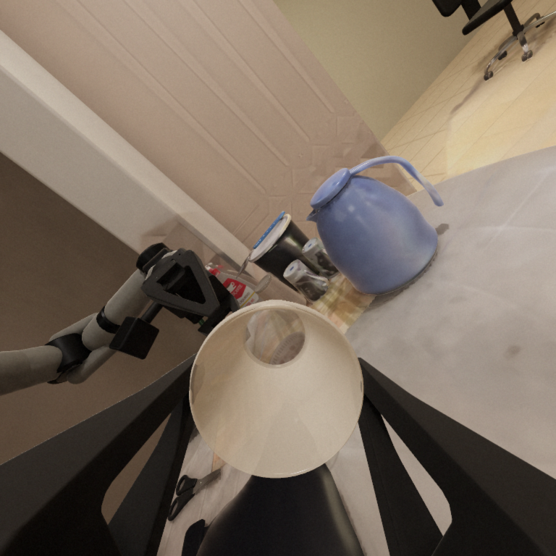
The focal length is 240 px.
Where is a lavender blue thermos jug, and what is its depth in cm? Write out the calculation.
Position in the image: (378, 248)
Edge pixels: (343, 186), (425, 268)
Size in the image = sqrt((425 - 343)^2 + (268 - 186)^2) = 116 px
Physical size: about 15.7 cm
Depth = focal length * physical size / size in the image = 240 * 15.7 / 116 = 32.5 cm
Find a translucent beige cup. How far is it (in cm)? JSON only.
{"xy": [245, 384], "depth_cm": 14.8}
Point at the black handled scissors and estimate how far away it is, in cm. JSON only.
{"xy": [186, 489], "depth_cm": 42.2}
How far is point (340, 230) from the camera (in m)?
0.328
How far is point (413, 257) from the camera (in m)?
0.325
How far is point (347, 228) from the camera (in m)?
0.321
